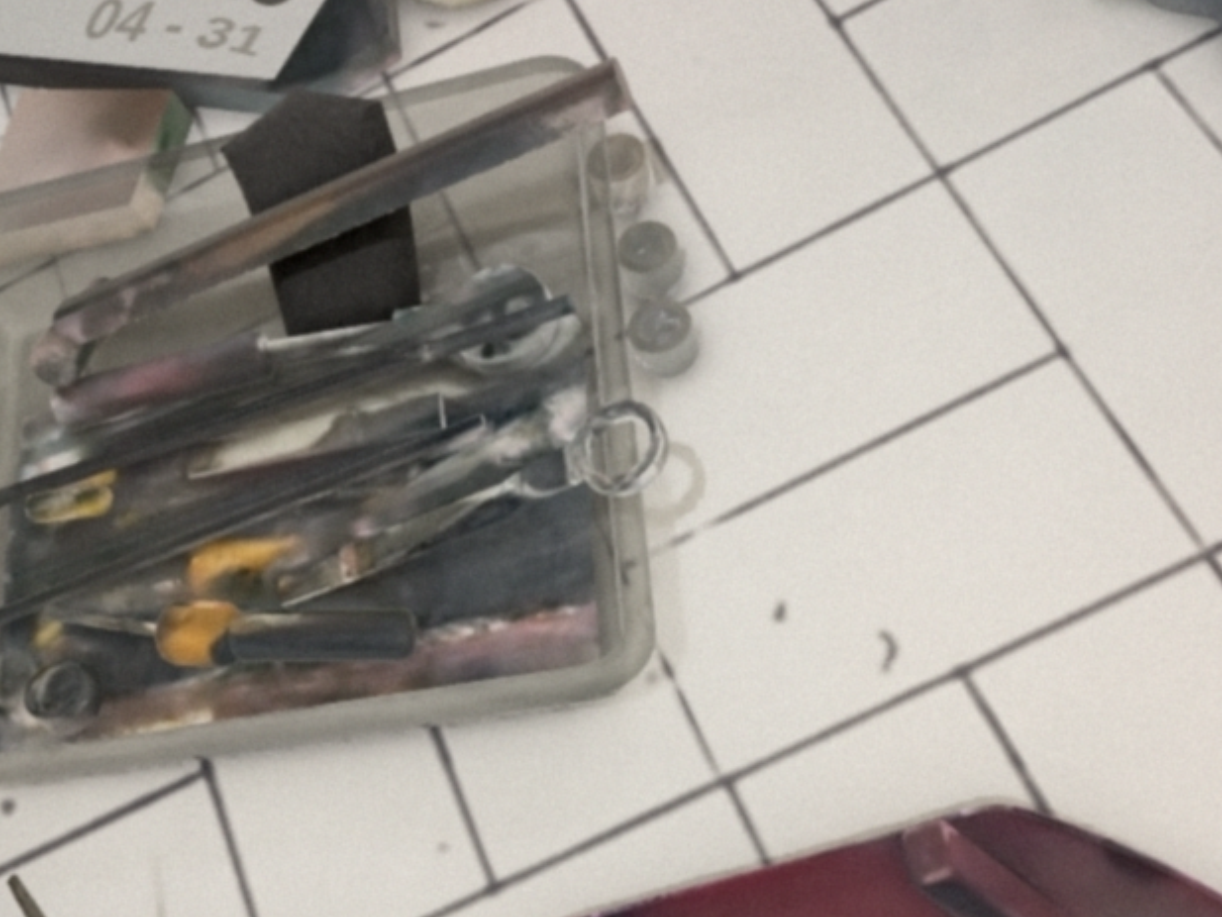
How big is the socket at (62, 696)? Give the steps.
Real span ≈ 3.3 cm
Edge pixels: (36, 671), (90, 724)
Span in pixels = √((90 − 36)² + (724 − 671)²) = 76 px
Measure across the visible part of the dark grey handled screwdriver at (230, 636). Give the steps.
Real span ≈ 2.6 cm
Edge pixels: (230, 604), (230, 665)
Span in pixels = 665 − 604 = 61 px
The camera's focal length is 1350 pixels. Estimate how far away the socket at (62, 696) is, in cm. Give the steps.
Depth = focal length × real span / span in pixels = 1350 × 3.3 / 76 = 58.6 cm
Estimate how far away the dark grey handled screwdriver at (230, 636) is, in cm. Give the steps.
Depth = focal length × real span / span in pixels = 1350 × 2.6 / 61 = 57.5 cm
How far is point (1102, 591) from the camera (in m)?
0.508
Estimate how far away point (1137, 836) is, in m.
0.475
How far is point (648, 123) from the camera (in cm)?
64.1
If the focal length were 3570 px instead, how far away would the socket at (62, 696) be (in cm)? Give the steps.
Depth = focal length × real span / span in pixels = 3570 × 3.3 / 76 = 155.0 cm
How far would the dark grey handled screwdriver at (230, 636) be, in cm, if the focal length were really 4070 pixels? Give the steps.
Depth = focal length × real span / span in pixels = 4070 × 2.6 / 61 = 173.5 cm
